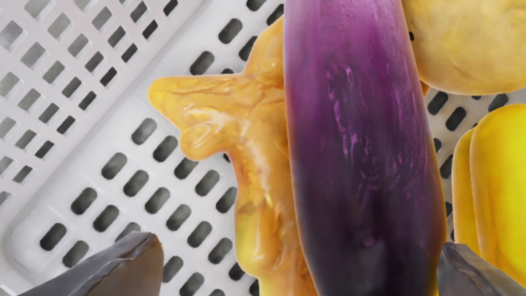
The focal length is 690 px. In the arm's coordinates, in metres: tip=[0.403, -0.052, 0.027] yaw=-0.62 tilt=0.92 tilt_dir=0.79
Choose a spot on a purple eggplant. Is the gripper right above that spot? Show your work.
Purple eggplant: pixel (383, 147)
Going straight down, the gripper lands at: (257, 217)
Gap right in the picture: about 0.030 m
Gap up in the picture: about 0.021 m
Picture right, in the arm's axes = (cos(yaw), sin(yaw)) = (cos(-0.62), sin(-0.62)) = (0.814, -0.581)
Picture up, in the arm's axes = (-sin(yaw), cos(yaw)) = (0.581, 0.814)
Move = gap right * picture right + gap up * picture up = 0.030 * (0.814, -0.581) + 0.021 * (0.581, 0.814) = (0.037, 0.000) m
Target = tip + move = (0.403, -0.052) + (0.037, 0.000) = (0.440, -0.052) m
Distance to move = sqrt(0.037^2 + 0.000^2) = 0.037 m
Lined up (within 0.02 m)? 0.037 >= 0.02, so no
